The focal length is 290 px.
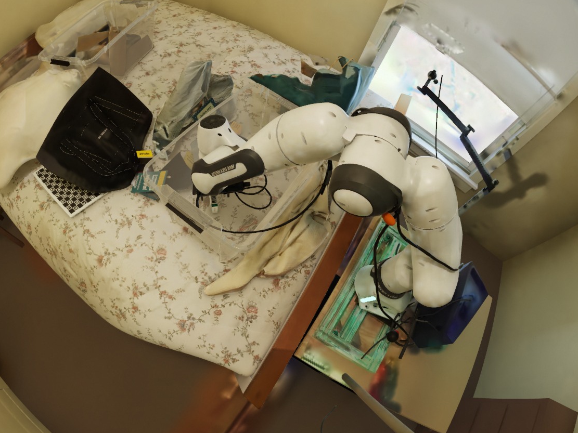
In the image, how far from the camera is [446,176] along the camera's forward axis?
1.406ft

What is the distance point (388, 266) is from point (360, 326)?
283 millimetres

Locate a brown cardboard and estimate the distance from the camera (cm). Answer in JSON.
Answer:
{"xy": [87, 40], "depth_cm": 91.6}

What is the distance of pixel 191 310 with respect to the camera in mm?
849

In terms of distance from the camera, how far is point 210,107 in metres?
1.061

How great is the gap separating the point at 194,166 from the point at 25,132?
814 millimetres

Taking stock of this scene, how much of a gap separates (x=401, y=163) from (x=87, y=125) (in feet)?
3.463

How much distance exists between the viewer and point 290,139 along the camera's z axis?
49.2cm

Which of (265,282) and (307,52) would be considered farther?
(307,52)

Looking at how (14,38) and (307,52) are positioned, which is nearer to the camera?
(14,38)

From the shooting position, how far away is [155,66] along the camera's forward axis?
1.249 meters

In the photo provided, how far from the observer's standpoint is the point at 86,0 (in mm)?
1015

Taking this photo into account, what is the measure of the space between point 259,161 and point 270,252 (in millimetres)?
452

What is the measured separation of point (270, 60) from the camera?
56.79 inches

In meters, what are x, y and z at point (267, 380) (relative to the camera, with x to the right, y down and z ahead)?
(-0.056, 0.440, 0.699)

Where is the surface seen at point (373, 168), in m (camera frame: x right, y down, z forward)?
(0.128, -0.072, 0.424)

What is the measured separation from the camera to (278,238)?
3.178ft

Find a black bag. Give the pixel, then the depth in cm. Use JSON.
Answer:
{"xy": [111, 139], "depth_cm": 92.2}

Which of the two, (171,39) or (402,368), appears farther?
(171,39)
